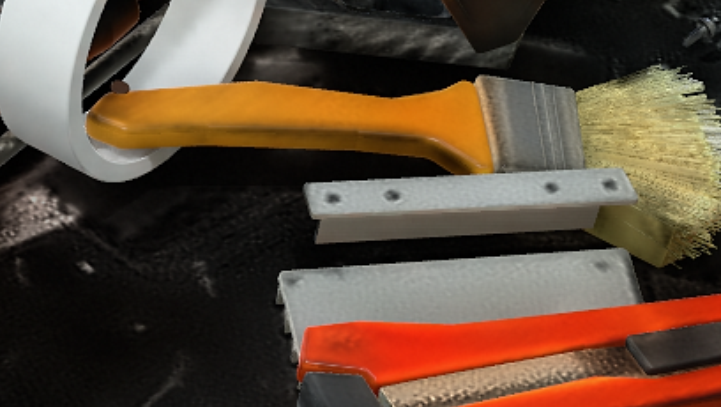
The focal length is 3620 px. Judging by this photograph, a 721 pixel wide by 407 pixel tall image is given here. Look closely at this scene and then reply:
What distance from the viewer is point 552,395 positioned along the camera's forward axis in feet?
2.945

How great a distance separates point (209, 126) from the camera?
3.083ft

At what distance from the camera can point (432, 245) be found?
37.68 inches

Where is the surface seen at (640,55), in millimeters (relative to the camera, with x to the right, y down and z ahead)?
(79, -42, 1018)

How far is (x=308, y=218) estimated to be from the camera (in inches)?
37.65

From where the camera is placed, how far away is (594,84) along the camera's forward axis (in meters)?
1.008

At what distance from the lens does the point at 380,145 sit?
95.2cm

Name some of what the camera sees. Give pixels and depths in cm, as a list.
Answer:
- orange utility knife (520,400): 89.5 cm
- brush (612,126): 96.9 cm

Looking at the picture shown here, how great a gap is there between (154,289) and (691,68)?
180 mm

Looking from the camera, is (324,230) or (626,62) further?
(626,62)

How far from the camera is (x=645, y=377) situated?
2.981 ft

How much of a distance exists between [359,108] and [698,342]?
0.112 metres

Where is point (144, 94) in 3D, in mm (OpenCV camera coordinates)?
(-56, -28, 942)

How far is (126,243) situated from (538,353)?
4.48 inches

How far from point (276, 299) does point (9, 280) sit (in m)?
0.069

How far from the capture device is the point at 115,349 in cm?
91.6

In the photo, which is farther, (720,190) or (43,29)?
(720,190)

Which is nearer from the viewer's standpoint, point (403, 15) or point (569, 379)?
point (569, 379)
